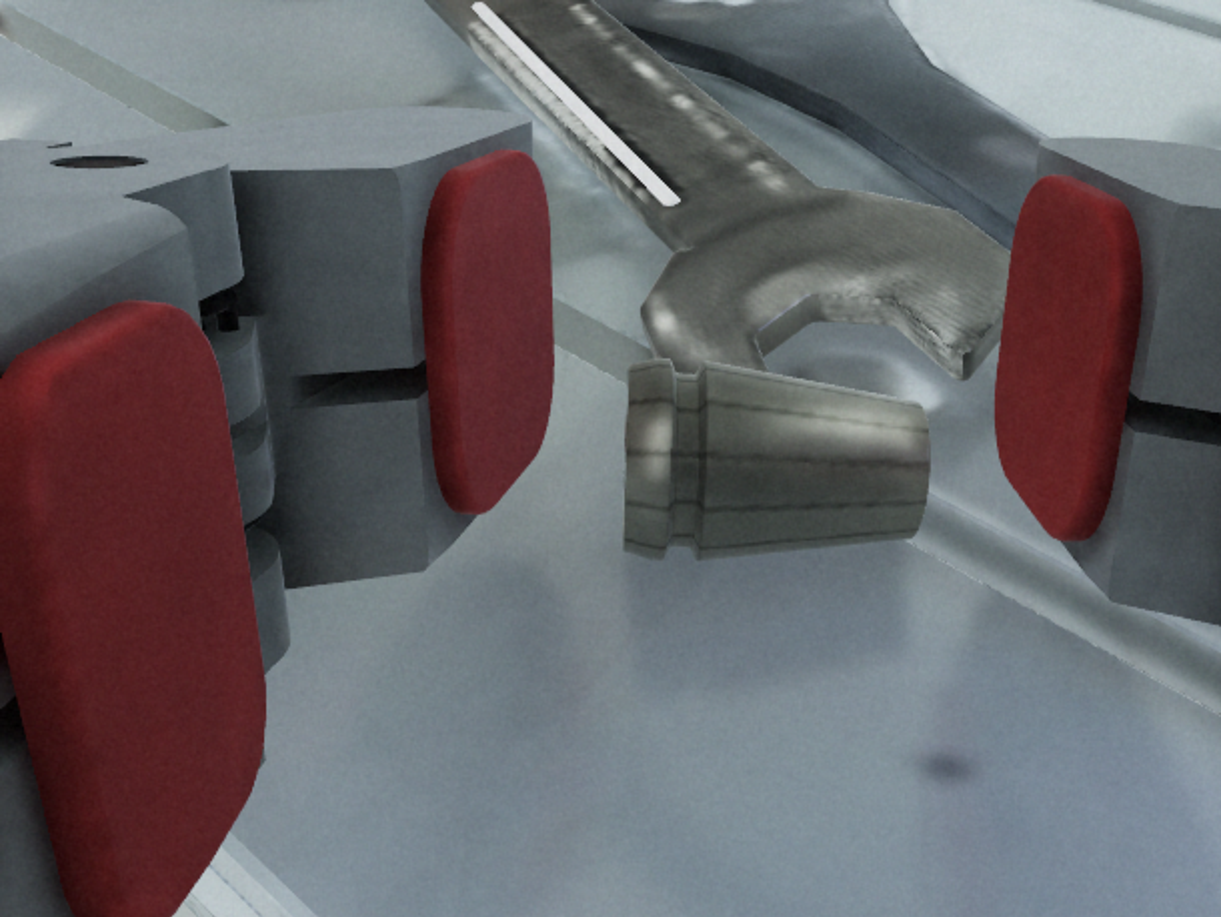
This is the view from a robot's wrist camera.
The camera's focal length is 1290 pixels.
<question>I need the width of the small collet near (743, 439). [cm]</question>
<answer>2 centimeters</answer>
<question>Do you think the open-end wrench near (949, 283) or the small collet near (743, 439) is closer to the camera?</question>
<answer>The small collet</answer>
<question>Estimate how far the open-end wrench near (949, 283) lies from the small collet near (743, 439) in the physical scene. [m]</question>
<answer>0.06 meters</answer>
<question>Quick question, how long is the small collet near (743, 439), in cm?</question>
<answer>3 centimeters</answer>
